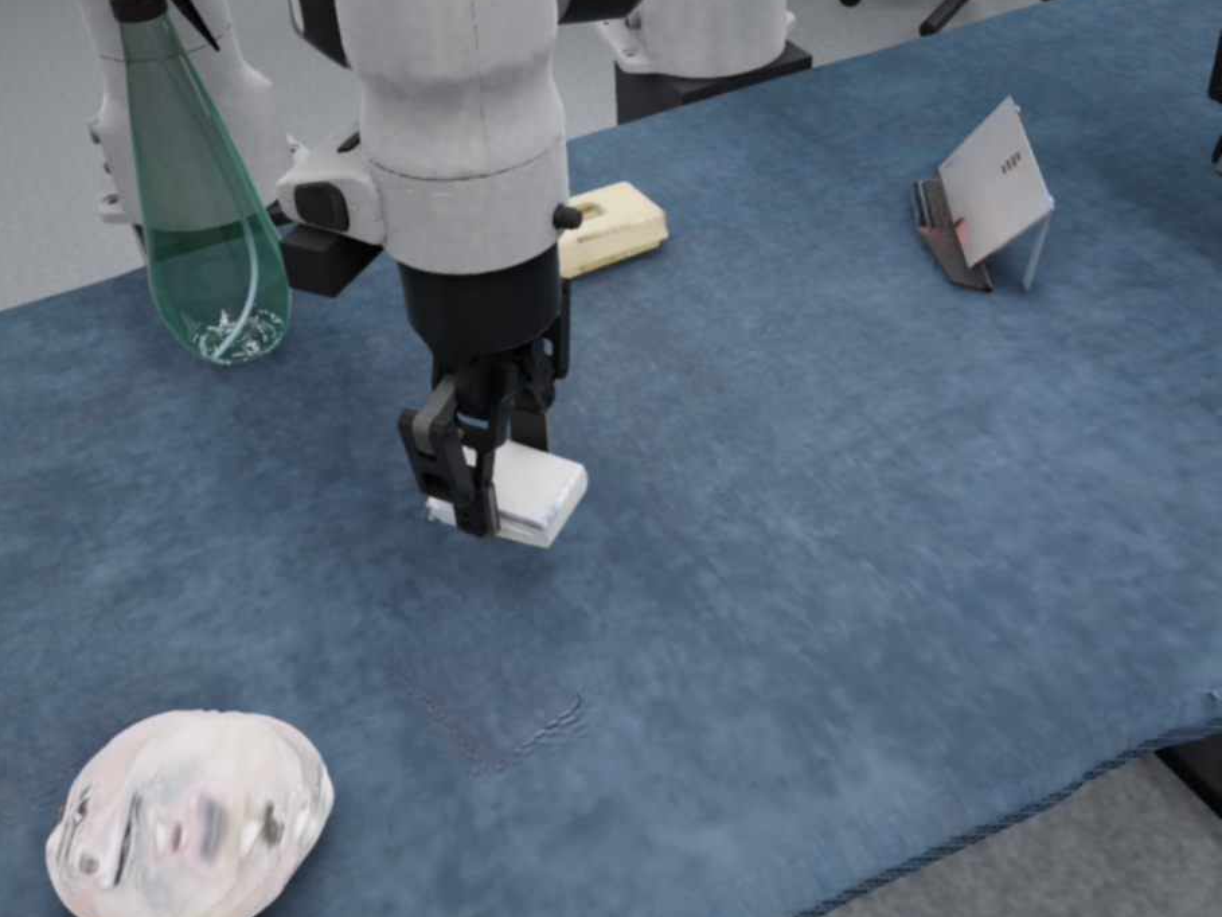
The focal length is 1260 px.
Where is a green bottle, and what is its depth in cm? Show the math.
Pixel: (190, 262)
Opposite edges: (163, 15), (236, 362)
Span in pixels = √((236 - 163)² + (362 - 15)²) = 355 px
Actual span ≈ 23.3 cm
Depth = focal length · actual span / span in pixels = 1260 · 23.3 / 355 = 82.7 cm
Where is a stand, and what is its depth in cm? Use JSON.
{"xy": [992, 167], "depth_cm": 90.8}
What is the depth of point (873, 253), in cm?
93.0
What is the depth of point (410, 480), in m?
0.79
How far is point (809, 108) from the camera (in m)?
1.10
